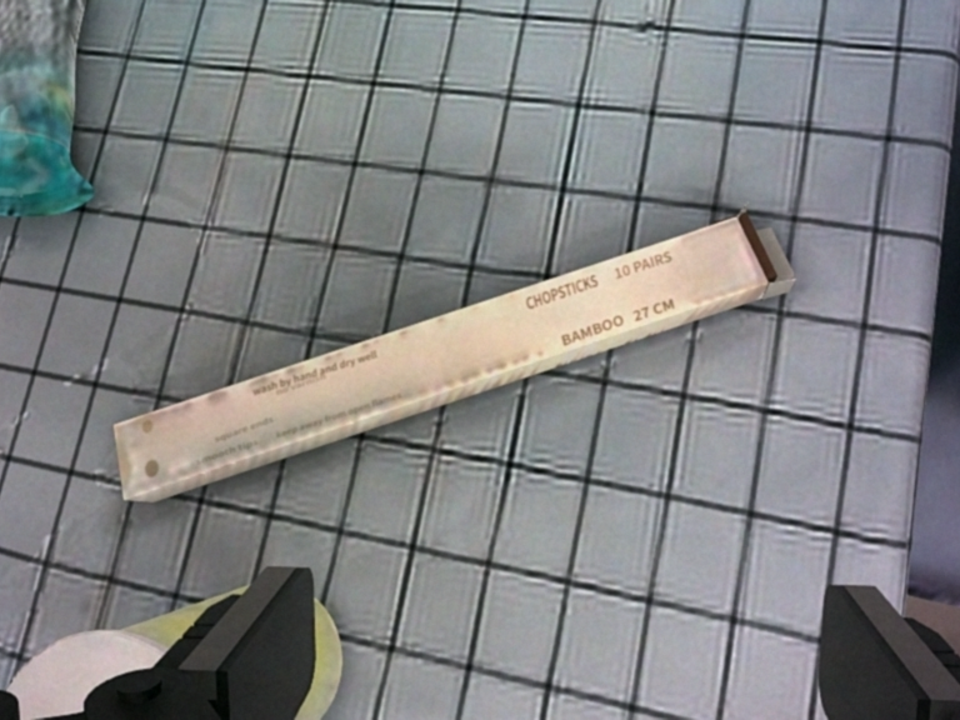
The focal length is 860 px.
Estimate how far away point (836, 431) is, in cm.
39.6
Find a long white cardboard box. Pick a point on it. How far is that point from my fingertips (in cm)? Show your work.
Where the fingertips would meet: at (563, 613), depth ≈ 15.1 cm
Long white cardboard box: at (494, 335), depth ≈ 40.4 cm
Forward = object depth − fingertip depth = 40.4 − 15.1 = 25.3 cm
Right of the fingertips ≈ -1.7 cm
Down from the fingertips ≈ -5.6 cm
Distance = √(forward² + right² + down²) = √(25.3² + (-1.7)² + (-5.6)²) = 26.0 cm
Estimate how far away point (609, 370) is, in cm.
41.8
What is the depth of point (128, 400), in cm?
45.7
